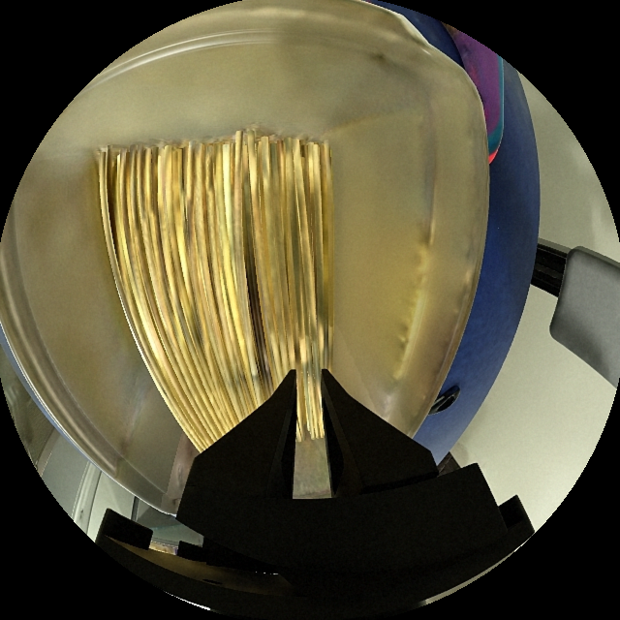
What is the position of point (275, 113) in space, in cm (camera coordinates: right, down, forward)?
(-1.7, -9.6, 7.5)

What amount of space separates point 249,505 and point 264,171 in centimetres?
12.4

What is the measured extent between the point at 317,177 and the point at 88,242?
0.452 ft

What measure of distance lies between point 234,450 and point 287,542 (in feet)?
0.084

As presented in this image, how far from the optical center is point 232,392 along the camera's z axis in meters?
0.147

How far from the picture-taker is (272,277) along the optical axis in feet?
0.378

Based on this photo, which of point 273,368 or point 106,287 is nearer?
point 106,287

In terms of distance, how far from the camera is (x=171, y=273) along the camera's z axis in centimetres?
10.3

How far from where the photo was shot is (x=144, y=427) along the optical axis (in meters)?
0.115

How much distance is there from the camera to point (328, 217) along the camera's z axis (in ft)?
0.387

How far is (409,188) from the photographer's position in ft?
0.209

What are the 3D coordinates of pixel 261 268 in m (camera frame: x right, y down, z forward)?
(-0.026, -0.022, 0.115)

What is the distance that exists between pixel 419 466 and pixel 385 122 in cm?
11.5

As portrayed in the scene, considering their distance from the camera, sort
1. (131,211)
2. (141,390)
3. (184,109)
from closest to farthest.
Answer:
(184,109), (131,211), (141,390)

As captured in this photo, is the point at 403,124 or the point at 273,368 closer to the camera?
the point at 403,124

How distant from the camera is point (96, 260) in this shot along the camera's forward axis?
0.083m

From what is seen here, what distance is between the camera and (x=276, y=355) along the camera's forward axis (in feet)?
0.451

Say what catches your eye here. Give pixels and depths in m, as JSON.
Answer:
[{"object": "thin yellow stick", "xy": [298, 168], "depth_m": 0.092}]
